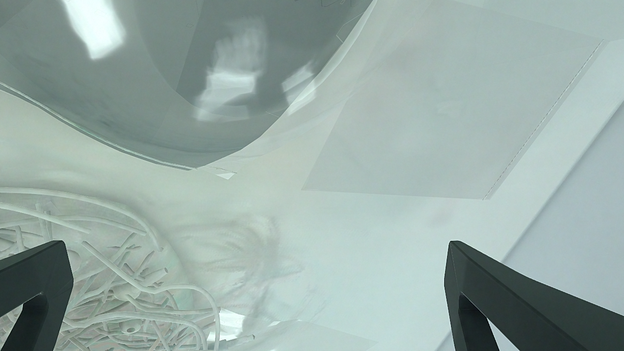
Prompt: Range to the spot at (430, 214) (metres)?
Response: 0.315 m

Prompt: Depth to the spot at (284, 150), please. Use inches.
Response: 9.8 in

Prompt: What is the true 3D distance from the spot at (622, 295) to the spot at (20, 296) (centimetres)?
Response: 28.4 cm

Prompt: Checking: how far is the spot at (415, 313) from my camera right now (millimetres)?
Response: 393 mm

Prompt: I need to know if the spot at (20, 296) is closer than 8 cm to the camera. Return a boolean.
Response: False

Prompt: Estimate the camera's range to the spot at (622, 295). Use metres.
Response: 0.297 m

